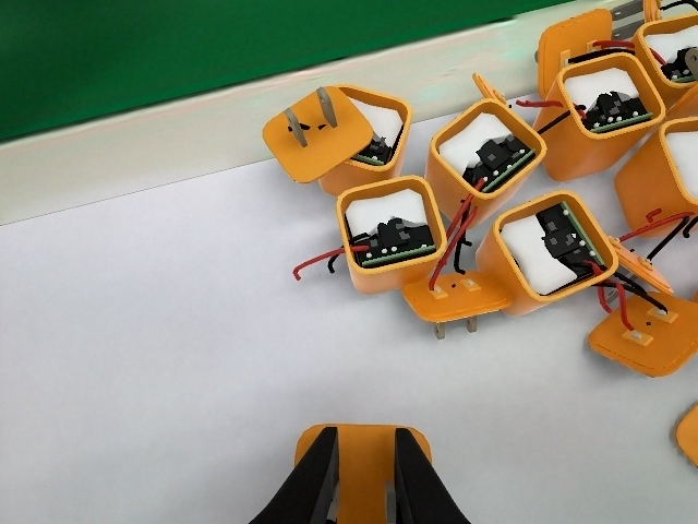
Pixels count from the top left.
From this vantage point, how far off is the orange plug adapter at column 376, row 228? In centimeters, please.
15.0 cm
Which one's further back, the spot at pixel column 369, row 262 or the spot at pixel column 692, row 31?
the spot at pixel column 692, row 31
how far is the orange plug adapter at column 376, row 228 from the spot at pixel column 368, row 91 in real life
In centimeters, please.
5.4 cm
